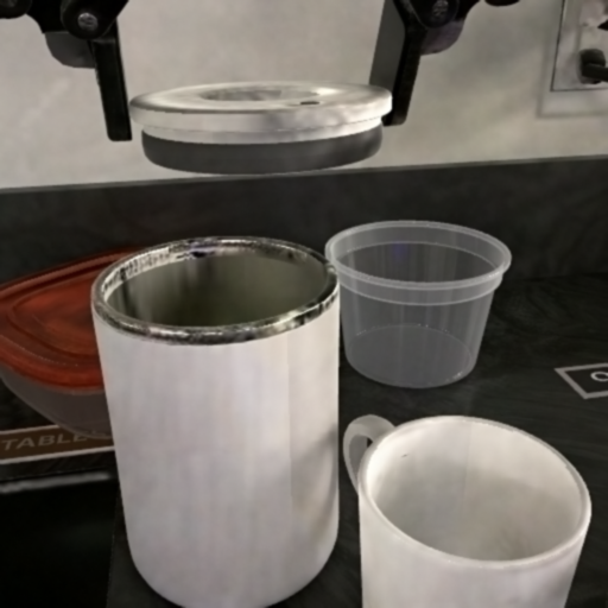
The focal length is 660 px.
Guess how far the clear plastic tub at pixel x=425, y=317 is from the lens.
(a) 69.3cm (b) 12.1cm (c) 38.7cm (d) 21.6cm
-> (c) 38.7cm
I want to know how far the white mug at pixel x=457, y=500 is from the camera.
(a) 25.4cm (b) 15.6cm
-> (a) 25.4cm
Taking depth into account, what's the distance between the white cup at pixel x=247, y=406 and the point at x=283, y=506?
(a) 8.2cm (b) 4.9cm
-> (b) 4.9cm
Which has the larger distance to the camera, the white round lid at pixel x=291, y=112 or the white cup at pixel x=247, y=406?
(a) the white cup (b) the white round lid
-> (a) the white cup
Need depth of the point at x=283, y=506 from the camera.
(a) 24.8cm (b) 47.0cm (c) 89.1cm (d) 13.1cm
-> (a) 24.8cm
